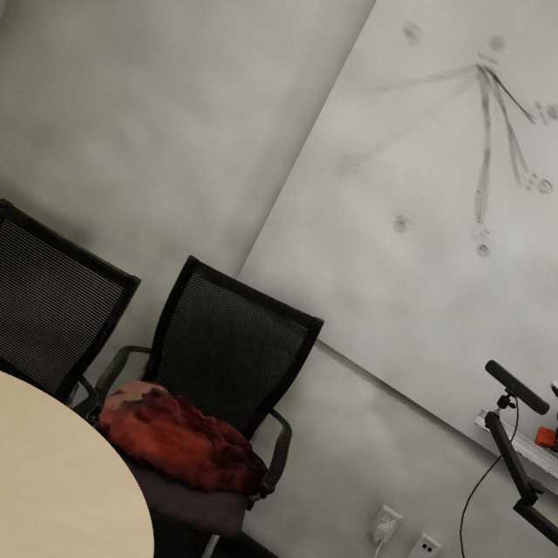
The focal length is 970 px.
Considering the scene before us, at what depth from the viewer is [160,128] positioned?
10.099ft

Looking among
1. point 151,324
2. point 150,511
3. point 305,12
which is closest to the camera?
point 150,511

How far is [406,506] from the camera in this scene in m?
3.021

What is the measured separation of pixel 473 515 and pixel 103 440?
4.082 ft

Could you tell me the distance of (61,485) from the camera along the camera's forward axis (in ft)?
6.863

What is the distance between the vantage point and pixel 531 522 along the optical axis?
6.248 ft

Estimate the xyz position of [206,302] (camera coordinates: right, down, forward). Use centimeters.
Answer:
(-21.7, 6.9, 288.8)

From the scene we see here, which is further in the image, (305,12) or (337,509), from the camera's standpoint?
(337,509)

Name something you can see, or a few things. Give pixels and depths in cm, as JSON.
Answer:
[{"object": "orange eraser", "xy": [545, 436], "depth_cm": 270.0}, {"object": "red cloth", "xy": [182, 455], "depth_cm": 274.0}]

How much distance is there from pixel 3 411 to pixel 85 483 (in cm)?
26.5

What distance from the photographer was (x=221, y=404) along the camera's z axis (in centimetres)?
298.5

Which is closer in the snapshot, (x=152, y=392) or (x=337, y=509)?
(x=152, y=392)

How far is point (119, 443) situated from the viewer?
270.7 cm

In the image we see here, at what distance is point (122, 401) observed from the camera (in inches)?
110.22

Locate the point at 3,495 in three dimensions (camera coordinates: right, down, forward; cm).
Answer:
(-56.3, 44.3, 198.6)

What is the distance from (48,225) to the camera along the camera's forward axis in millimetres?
3316

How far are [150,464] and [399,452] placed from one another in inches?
30.54

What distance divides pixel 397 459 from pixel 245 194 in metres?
0.946
